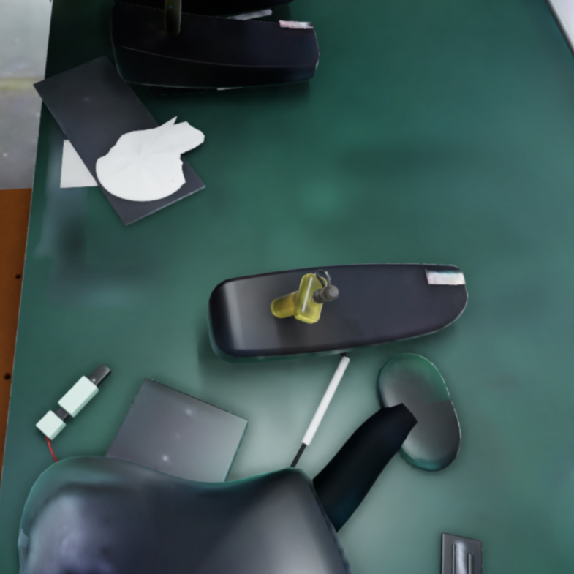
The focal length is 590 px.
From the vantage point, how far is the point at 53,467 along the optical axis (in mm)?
381

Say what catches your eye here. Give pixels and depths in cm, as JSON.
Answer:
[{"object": "dark grey plate", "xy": [173, 431], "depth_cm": 40.4}, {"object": "white cloth", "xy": [155, 166], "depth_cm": 51.4}]

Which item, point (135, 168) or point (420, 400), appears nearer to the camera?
point (420, 400)

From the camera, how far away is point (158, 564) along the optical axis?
0.351 m

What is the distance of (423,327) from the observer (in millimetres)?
431

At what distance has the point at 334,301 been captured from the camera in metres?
0.415

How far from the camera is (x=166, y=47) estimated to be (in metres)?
0.503

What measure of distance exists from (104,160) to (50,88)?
0.377 ft

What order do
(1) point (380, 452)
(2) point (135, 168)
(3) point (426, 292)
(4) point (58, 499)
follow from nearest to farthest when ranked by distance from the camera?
(4) point (58, 499)
(1) point (380, 452)
(3) point (426, 292)
(2) point (135, 168)

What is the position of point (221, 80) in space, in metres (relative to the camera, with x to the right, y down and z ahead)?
(-0.061, -0.188, 0.530)

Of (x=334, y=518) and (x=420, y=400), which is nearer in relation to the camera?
(x=334, y=518)

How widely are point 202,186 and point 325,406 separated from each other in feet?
0.725

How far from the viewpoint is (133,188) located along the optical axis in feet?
1.652

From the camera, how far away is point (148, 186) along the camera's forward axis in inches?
19.88

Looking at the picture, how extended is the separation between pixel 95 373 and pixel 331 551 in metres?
0.203

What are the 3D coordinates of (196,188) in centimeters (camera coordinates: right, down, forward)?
(-8.1, -8.8, 51.7)

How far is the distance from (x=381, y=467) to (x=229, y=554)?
119mm

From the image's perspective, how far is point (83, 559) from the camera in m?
0.354
